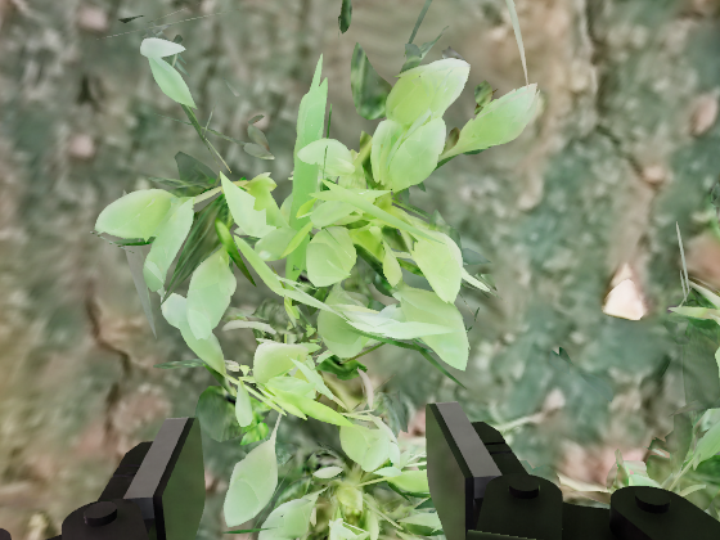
Operator: From this vantage point, how far off is the pale shard at 628,300?
Robot: 24.7 cm.
Operator: I want to know how far the green weed at 244,413 is from the camera.
Robot: 21.8 cm.
Operator: How much distance separates the camera from the spot at pixel 198,449?
Robot: 14.8 cm.
Operator: 20 cm: is the spot at pixel 358,202 farther than that from the camera?
Robot: Nope.
Operator: Which is the closer of the two, the spot at pixel 503,480 or the spot at pixel 176,203?
Robot: The spot at pixel 503,480.
Operator: I'd like to know which is nearer the camera: the spot at pixel 188,440 or the spot at pixel 126,220.
Robot: The spot at pixel 188,440.
Operator: What's the distance to the spot at pixel 329,315 from the camera position?
Robot: 21.7 cm.
